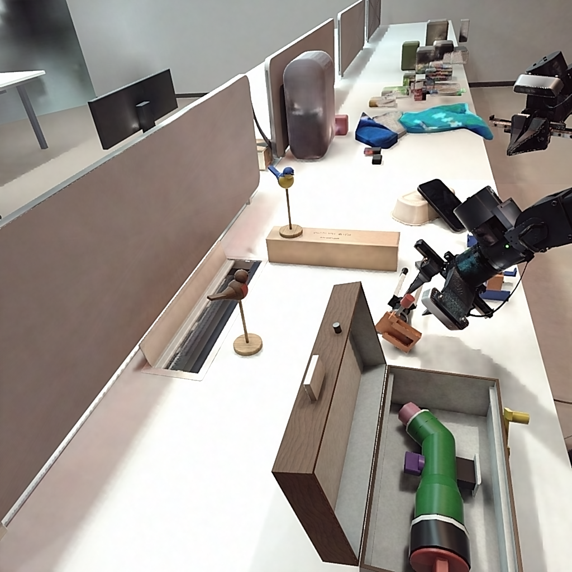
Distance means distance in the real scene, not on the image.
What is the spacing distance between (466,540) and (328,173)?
3.940 ft

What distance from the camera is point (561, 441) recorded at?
2.015 feet

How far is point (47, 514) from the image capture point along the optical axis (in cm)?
59.4

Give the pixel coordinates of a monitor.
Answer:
(149, 92)

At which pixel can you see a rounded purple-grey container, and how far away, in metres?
(301, 99), 1.468 metres

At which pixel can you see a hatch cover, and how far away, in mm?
(210, 275), 1015 mm

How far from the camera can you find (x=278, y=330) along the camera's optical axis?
85.6cm

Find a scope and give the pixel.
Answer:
(430,511)

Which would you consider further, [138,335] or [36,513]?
[138,335]

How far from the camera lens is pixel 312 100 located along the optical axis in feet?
4.810

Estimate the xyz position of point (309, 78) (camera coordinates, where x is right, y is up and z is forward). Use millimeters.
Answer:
(75, 659, 1427)

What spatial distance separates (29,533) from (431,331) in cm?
68.1

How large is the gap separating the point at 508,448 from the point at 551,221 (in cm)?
28.5

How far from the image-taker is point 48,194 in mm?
601

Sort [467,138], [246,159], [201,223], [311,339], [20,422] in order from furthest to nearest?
[467,138] → [246,159] → [201,223] → [311,339] → [20,422]

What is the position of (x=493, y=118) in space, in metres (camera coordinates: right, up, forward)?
(0.412, 0.332, 0.891)

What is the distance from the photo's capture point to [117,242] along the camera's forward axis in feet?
2.437

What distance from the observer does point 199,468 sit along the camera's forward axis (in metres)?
0.629

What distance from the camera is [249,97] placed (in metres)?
1.257

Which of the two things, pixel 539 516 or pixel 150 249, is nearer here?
pixel 539 516

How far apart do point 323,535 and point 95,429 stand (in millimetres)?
437
